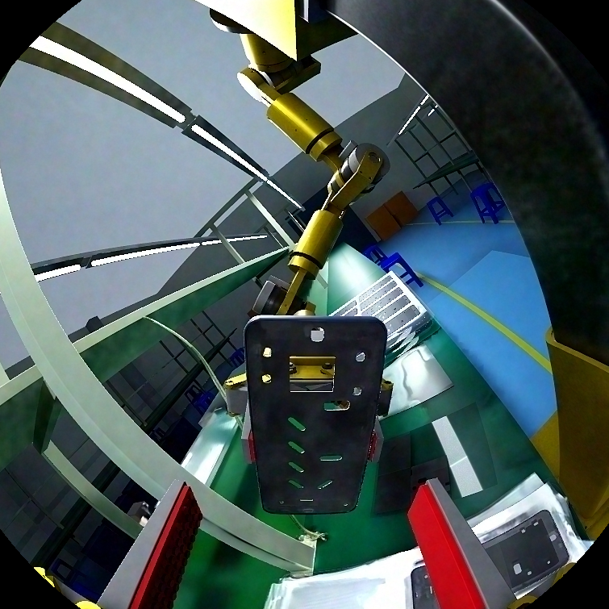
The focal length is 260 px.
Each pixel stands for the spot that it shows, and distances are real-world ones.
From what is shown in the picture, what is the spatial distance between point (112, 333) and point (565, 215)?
549mm

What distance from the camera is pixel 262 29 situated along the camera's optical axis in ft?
0.619

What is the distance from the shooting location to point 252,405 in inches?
5.42

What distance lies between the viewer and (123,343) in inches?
16.94

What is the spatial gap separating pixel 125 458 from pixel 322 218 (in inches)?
19.41

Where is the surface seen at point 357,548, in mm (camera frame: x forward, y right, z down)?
(245, 76, 343)

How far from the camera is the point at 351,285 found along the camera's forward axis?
159.6cm

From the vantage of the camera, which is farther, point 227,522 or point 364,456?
point 227,522

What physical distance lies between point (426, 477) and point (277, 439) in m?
0.290

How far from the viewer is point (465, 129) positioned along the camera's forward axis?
0.478 feet

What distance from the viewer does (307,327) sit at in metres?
0.129

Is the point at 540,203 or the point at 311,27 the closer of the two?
the point at 540,203

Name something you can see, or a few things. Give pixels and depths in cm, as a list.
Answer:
- grey metal post (120, 427): 20.7 cm
- transparent sheet (473, 456): 25.8 cm

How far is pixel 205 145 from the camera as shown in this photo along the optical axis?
0.972 meters

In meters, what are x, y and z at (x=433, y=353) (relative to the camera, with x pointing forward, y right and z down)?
(0.522, 0.287, 0.109)

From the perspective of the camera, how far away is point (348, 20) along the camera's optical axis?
0.409 feet

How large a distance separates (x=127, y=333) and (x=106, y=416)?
243 mm

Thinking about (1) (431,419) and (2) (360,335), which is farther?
(1) (431,419)
